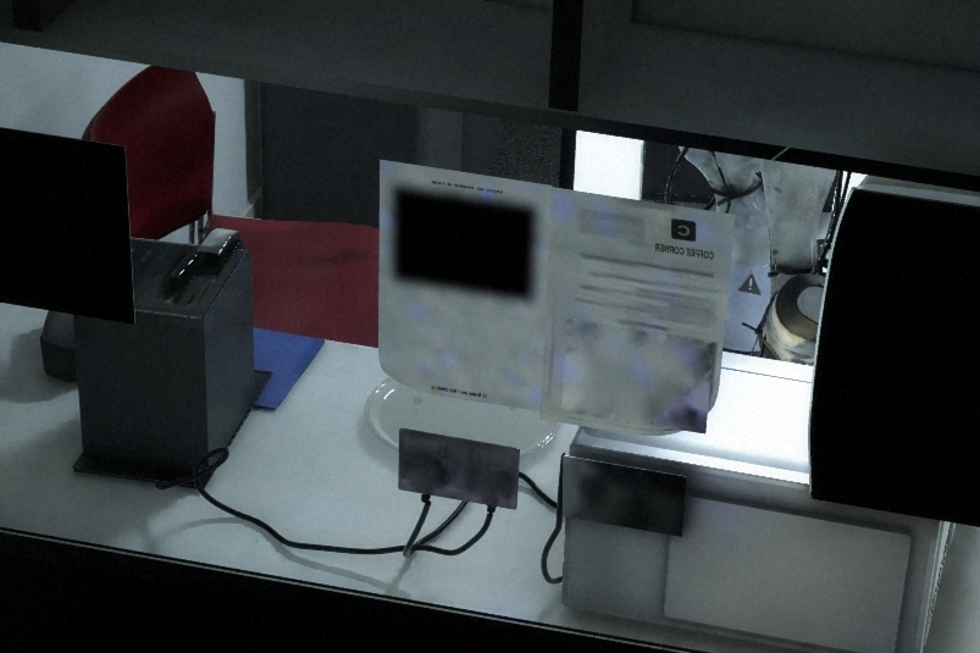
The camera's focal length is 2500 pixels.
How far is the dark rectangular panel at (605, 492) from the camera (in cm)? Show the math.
Physical size ≈ 14.5 cm
Endpoints: (562, 485), (684, 506)
Size in pixels = √((684 - 562)² + (506 - 485)²) = 124 px
Depth = focal length × physical size / size in pixels = 2500 × 14.5 / 124 = 292.3 cm
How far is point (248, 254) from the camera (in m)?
3.276
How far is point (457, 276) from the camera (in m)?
2.795
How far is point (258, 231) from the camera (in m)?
4.610
